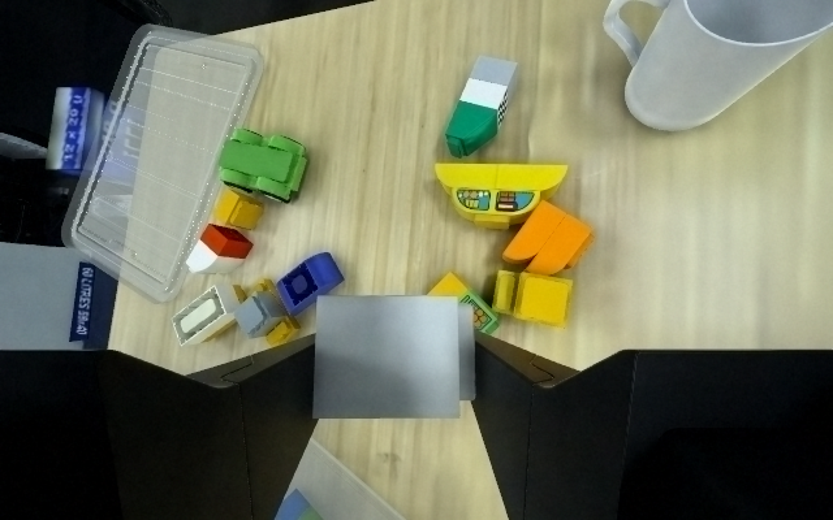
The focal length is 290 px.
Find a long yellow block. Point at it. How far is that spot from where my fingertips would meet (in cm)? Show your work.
Where the fingertips would meet: at (397, 344), depth: about 10.4 cm
Long yellow block: at (509, 187), depth: about 21.4 cm
Forward = object depth - fingertip depth = 21.4 - 10.4 = 11.0 cm
Right of the fingertips: about 7.5 cm
Down from the fingertips: about -8.3 cm
Total distance = sqrt(forward^2 + right^2 + down^2) = sqrt(11.0^2 + 7.5^2 + (-8.3)^2) = 15.7 cm
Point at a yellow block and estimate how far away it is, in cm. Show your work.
Position in the image: (512, 290)
Edges: (494, 292), (568, 304)
Size in the image = sqrt((568 - 494)^2 + (304 - 292)^2) = 75 px
Real size: about 5.2 cm
Depth = focal length * real size / size in the image = 290 * 5.2 / 75 = 20.1 cm
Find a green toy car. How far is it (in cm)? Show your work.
Position in the image: (255, 157)
Edges: (254, 190), (269, 137)
Size in the image = sqrt((269 - 254)^2 + (190 - 137)^2) = 55 px
Real size: about 5.6 cm
Depth = focal length * real size / size in the image = 290 * 5.6 / 55 = 29.5 cm
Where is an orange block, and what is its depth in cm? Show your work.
Position in the image: (566, 238)
Edges: (523, 225), (575, 263)
Size in the image = sqrt((575 - 523)^2 + (263 - 225)^2) = 64 px
Real size: about 4.3 cm
Depth = focal length * real size / size in the image = 290 * 4.3 / 64 = 19.5 cm
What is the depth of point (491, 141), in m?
0.254
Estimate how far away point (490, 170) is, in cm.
21.9
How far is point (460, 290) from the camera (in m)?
0.217
